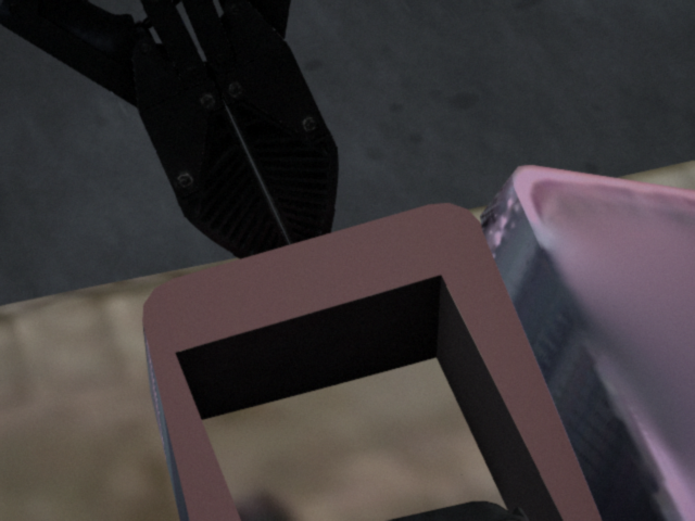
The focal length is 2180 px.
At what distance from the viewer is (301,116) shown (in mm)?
657

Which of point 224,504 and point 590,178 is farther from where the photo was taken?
point 590,178

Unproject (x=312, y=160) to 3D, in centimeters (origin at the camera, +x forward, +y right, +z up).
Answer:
(66.1, -1.1, 3.0)

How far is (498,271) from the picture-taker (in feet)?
2.12

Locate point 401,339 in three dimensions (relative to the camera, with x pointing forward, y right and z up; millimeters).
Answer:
(662, 16, -24)

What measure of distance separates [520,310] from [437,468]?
58 mm

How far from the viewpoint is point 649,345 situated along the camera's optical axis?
62.1 centimetres

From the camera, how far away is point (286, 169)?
66.1 cm

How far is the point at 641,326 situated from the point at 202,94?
5.77 inches

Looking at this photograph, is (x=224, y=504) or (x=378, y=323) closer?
(x=224, y=504)

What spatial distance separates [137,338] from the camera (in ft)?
2.22

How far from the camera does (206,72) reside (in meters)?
0.66

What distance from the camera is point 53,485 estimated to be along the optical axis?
64.0 centimetres

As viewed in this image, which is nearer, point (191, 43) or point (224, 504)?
point (224, 504)

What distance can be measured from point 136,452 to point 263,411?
41 millimetres

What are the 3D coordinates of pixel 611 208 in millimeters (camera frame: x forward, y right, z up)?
(664, 81, 16)

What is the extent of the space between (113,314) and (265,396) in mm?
59

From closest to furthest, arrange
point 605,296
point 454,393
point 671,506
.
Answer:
point 671,506 < point 605,296 < point 454,393

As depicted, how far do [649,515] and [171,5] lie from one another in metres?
0.21

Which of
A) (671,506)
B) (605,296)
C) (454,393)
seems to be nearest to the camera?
(671,506)

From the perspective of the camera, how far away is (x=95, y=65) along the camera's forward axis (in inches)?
25.52

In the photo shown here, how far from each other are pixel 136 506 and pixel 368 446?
72 millimetres

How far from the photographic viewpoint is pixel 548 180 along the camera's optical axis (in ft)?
2.15
